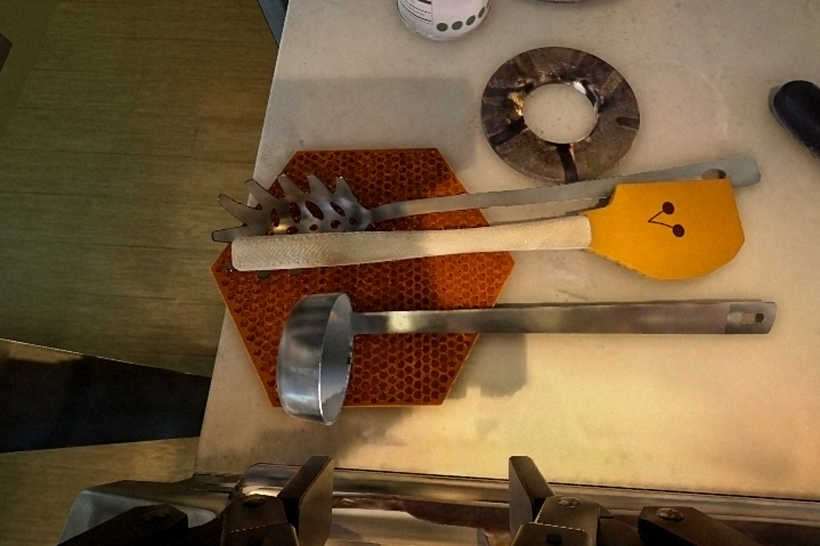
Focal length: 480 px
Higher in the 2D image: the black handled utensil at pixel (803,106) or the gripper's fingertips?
the black handled utensil at pixel (803,106)
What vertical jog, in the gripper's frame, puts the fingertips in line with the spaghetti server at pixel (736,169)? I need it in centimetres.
up by 14.9 centimetres
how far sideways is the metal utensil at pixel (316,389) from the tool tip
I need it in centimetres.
left by 5.0 centimetres
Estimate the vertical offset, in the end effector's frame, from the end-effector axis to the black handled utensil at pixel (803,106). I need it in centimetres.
up by 19.1 centimetres
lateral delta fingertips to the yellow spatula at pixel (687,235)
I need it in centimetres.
right by 16.5 centimetres
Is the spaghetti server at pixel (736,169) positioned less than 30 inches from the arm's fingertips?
yep
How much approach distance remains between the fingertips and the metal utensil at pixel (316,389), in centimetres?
about 7.1 centimetres
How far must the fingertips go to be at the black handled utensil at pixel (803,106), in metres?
about 0.352 metres
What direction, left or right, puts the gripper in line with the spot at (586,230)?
right
